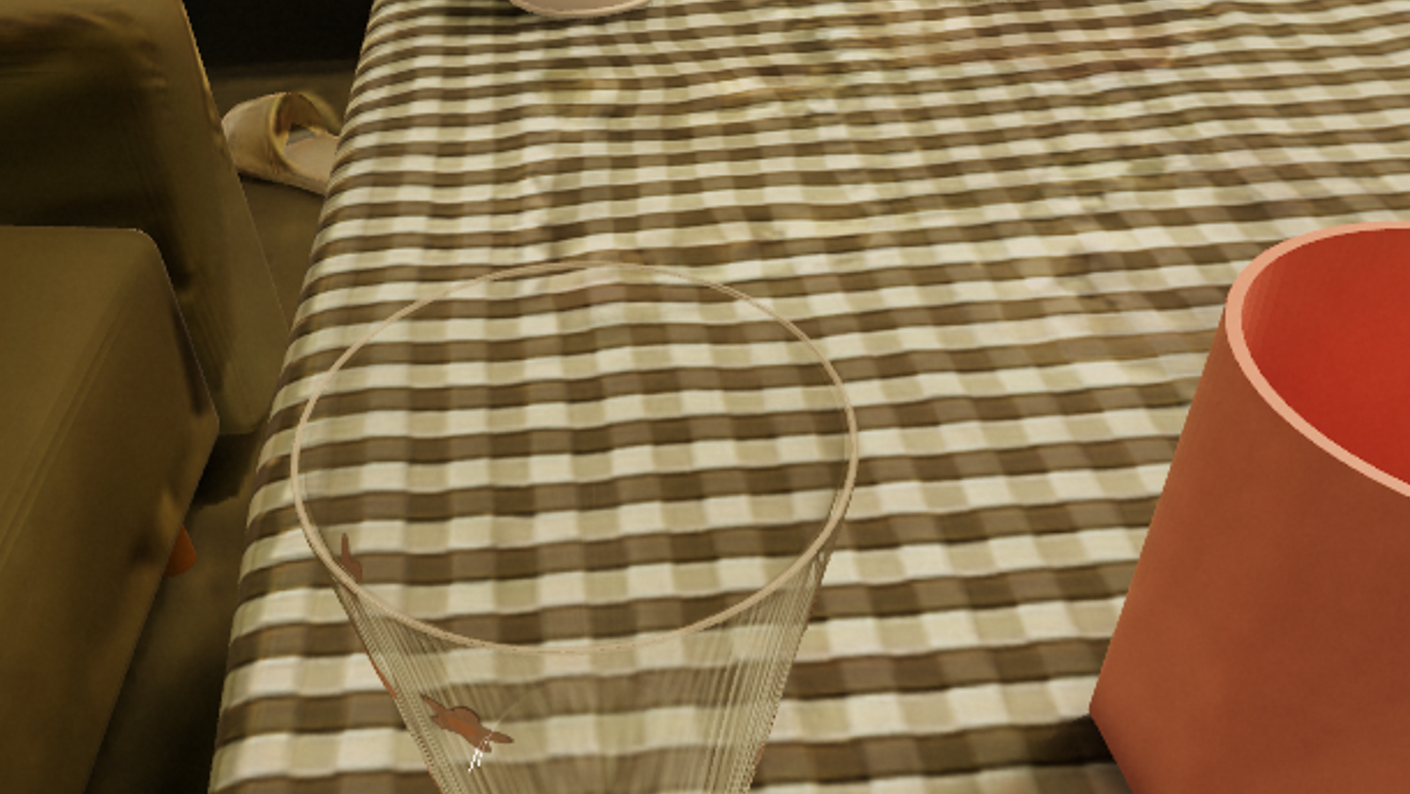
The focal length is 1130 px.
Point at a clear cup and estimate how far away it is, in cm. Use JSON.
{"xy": [617, 432], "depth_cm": 19.5}
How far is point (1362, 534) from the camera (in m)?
0.137
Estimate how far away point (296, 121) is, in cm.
133.6
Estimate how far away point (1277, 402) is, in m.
0.142
